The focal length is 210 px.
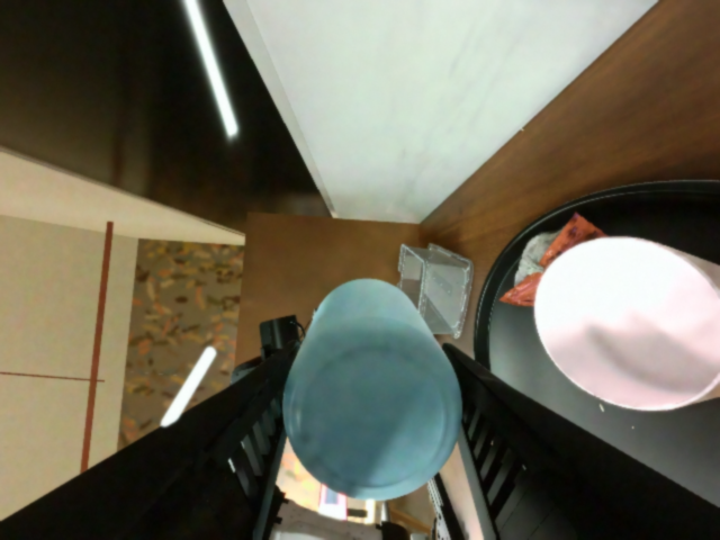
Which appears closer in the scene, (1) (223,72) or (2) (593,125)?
(2) (593,125)

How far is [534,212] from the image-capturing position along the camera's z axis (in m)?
0.297

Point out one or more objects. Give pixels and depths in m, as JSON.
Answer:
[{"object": "clear plastic container", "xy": [469, 266], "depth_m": 0.449}, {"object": "small white bowl", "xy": [624, 348], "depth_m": 0.180}, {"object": "blue cup", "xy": [357, 369], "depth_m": 0.064}, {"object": "crumpled tissue", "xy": [543, 243], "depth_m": 0.246}]

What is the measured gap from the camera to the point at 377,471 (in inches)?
2.52

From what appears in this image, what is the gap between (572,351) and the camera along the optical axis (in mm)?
197

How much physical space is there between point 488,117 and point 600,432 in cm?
39.6

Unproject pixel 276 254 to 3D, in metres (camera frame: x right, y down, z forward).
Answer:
(-0.374, -0.068, 0.954)

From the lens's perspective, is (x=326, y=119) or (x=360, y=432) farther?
(x=326, y=119)

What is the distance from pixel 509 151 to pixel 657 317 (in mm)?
311

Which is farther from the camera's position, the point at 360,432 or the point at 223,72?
the point at 223,72

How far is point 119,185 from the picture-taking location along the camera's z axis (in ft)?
2.858

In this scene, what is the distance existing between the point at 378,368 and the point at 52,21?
22.75 inches

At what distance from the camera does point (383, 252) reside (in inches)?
37.17

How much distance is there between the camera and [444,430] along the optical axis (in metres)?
0.064

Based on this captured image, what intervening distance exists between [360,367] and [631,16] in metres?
0.375

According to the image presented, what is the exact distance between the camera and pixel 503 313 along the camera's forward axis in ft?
1.116

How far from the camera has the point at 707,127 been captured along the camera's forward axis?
0.149 metres

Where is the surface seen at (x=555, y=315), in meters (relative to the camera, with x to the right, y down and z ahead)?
(0.195, 0.045, 0.214)
